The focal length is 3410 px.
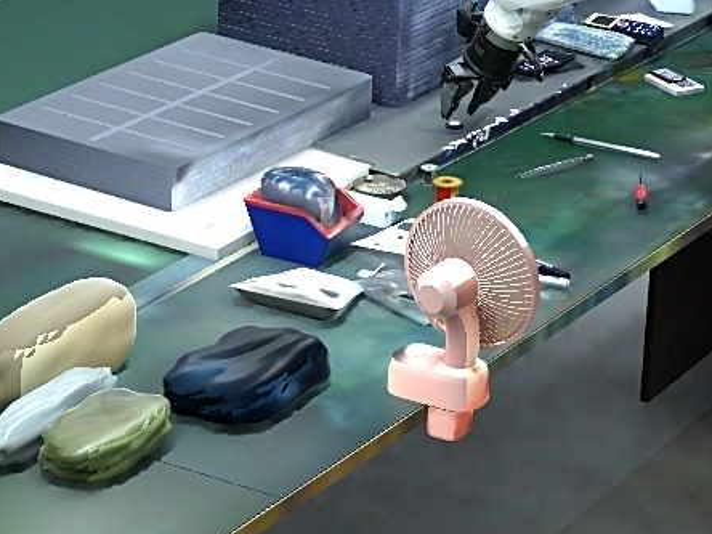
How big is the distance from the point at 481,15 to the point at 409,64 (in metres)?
0.209

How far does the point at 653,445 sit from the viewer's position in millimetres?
5900

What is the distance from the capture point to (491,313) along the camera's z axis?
4.032m

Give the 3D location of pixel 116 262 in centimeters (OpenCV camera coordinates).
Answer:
(-31.4, -0.6, 446.5)

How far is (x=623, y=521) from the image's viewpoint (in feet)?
18.437

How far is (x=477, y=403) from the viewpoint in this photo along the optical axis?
4.089 m

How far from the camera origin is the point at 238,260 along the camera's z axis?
4.499m

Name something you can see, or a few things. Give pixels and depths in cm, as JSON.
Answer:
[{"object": "keypad phone", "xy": [645, 29], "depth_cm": 531.4}, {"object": "white board", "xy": [222, 234], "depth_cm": 450.6}, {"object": "blue parts bin", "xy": [297, 238], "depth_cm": 448.1}]

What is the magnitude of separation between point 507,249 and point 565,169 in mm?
863

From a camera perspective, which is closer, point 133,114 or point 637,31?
point 133,114

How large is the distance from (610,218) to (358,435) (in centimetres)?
80.6

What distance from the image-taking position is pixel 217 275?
4451 mm

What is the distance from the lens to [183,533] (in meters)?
3.759

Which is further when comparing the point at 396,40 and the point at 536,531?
the point at 536,531

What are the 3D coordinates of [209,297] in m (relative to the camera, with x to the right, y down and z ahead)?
(-0.188, 0.039, 4.380)

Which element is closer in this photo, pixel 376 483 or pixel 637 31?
pixel 637 31

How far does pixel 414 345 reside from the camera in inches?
163.11

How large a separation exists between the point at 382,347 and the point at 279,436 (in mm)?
299
